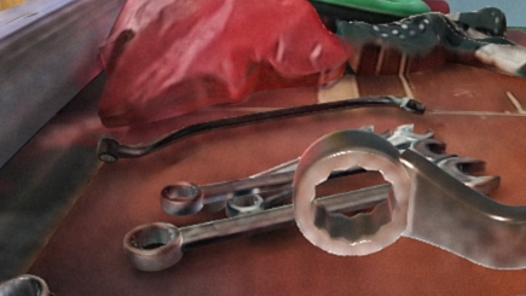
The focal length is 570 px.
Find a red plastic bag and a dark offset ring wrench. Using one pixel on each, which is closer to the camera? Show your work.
Red plastic bag: pixel (242, 46), depth: about 35.5 cm
Dark offset ring wrench: pixel (497, 227), depth: about 9.6 cm
Comparison: 9.6 < 35.5
Closer: dark offset ring wrench
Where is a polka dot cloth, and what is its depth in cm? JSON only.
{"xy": [381, 45], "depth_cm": 40.6}
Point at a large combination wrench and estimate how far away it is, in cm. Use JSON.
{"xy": [264, 221], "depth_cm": 22.7}
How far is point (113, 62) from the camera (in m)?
0.34
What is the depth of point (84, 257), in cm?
21.4
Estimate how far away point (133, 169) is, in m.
0.28
